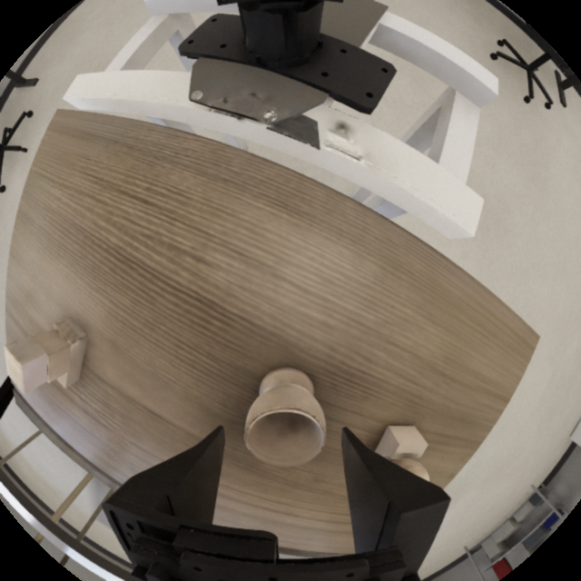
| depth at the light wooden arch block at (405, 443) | 0.154m |
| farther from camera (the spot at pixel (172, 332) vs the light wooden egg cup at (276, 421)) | the spot at pixel (172, 332) |
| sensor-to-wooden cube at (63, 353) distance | 0.138m |
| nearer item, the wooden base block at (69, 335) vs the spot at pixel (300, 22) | the spot at pixel (300, 22) |
